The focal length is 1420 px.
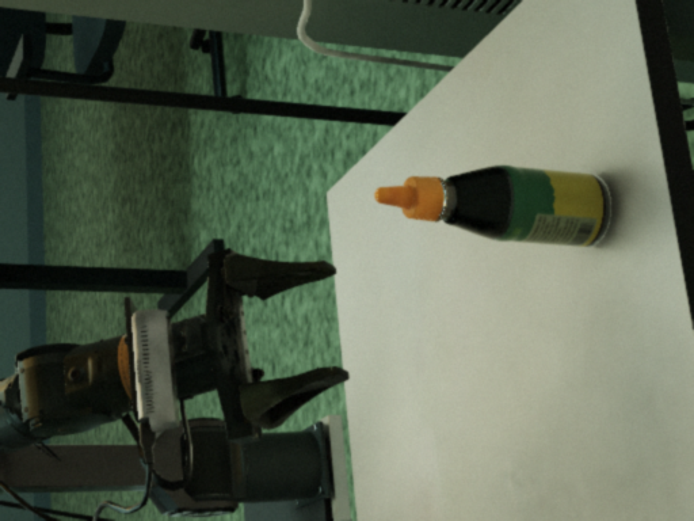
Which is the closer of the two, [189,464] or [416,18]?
[189,464]

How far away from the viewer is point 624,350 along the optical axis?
3.358 feet

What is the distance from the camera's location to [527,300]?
1.153 meters

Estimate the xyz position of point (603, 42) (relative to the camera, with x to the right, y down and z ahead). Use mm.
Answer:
(193, -164, 1064)

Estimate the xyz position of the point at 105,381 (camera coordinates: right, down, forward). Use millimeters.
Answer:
(-178, 89, 1041)

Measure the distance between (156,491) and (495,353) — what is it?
413mm

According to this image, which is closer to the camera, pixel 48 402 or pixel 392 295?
pixel 48 402

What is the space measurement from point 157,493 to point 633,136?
645 millimetres

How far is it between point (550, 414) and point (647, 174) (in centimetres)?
21.8

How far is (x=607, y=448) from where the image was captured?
3.404 ft

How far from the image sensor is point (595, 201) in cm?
103.4

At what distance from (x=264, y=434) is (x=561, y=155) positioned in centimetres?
52.1

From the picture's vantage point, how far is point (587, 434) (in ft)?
3.489

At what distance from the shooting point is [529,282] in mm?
1152

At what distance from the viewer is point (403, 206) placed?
1000 mm

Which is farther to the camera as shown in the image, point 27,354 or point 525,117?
point 525,117

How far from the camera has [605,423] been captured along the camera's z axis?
104.2cm
